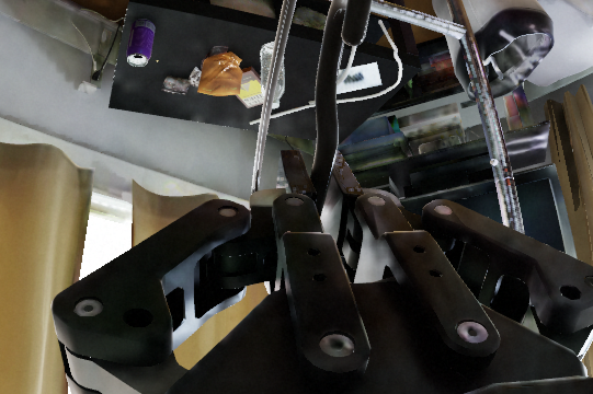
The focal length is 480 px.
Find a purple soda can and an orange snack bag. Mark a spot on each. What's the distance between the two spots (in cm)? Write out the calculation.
Purple soda can: pixel (139, 56), depth: about 119.9 cm
Orange snack bag: pixel (226, 82), depth: about 134.7 cm
Gap in the image plane: about 22.5 cm
Depth gap = 134.7 - 119.9 = 14.8 cm
Distance = sqrt(gap in the image plane^2 + depth gap^2) = sqrt(22.5^2 + 14.8^2) = 26.9 cm
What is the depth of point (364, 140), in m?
2.034
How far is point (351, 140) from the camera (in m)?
2.068
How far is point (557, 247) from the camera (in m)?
1.541
